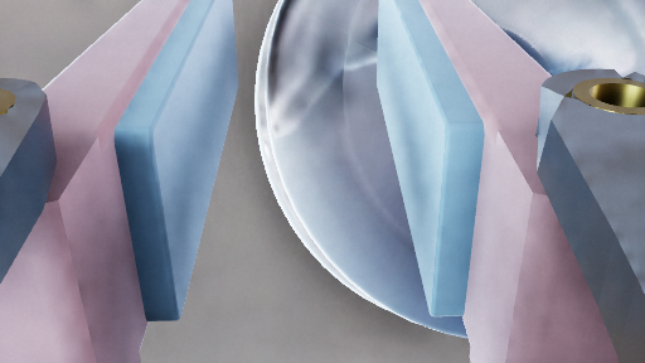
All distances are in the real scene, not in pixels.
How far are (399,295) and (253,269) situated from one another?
3.1cm

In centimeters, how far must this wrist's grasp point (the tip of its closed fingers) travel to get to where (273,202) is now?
3.7

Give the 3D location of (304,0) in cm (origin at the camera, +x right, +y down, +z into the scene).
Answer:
(-0.3, -2.9, 11.1)

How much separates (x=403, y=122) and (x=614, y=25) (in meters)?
0.07

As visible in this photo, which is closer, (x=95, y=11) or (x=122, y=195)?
(x=122, y=195)

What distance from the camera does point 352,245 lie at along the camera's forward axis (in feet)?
0.36

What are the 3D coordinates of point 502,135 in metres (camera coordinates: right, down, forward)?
(0.013, -0.003, 0.049)

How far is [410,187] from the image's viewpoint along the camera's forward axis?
0.07 metres

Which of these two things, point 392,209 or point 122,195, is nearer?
point 122,195

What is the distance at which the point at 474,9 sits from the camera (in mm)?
79

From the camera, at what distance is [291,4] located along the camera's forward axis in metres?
0.11

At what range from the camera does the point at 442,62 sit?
66 millimetres

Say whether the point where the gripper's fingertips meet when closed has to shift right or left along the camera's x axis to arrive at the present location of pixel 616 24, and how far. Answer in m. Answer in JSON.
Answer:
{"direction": "right", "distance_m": 0.059}

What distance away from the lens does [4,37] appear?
0.12 m

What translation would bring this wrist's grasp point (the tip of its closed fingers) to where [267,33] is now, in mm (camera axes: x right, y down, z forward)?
(-7, -3, 17)

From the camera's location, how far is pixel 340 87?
11.3cm

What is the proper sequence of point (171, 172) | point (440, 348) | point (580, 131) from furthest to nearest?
point (440, 348)
point (171, 172)
point (580, 131)

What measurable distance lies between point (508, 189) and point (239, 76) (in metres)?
0.09

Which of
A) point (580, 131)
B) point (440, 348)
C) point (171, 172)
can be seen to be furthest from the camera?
point (440, 348)

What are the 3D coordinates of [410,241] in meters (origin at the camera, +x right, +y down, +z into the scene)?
(0.014, 0.010, 0.113)

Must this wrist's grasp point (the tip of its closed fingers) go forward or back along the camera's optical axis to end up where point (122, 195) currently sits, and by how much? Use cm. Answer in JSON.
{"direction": "back", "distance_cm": 5.2}

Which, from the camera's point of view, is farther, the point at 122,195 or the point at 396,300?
the point at 396,300

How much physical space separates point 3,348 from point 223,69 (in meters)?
0.06

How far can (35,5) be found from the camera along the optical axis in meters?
0.12

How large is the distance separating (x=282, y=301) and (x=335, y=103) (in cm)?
4.2

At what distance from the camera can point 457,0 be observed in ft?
0.27

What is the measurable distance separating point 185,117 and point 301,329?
0.07 meters
